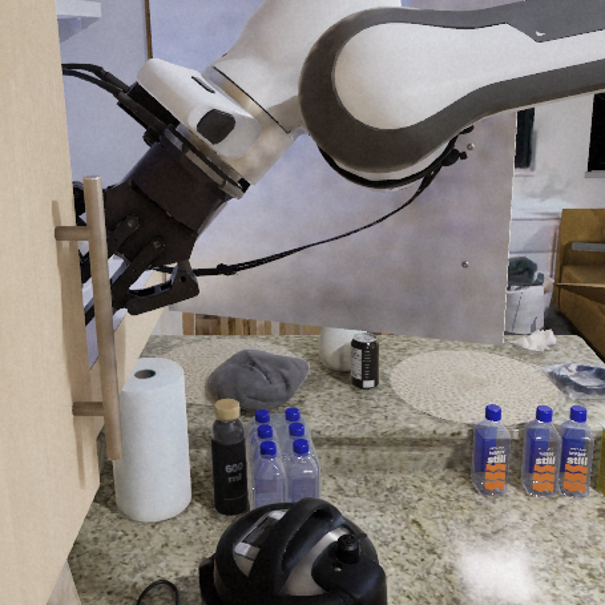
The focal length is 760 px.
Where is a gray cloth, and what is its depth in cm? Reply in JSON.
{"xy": [278, 383], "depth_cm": 167.9}
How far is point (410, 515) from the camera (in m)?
1.488
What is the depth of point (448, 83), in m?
0.439
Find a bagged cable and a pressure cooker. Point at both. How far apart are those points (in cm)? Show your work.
Bagged cable: pixel (587, 387), depth ~ 167.7 cm
Pressure cooker: pixel (327, 560), depth ~ 99.5 cm
Offset in the image plane ~ 65.6 cm
Depth offset = 167.7 - 99.5 = 68.2 cm
Straight-line distance = sqrt(offset in the image plane**2 + depth offset**2) = sqrt(65.6**2 + 68.2**2) = 94.6 cm
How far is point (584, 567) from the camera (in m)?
1.331
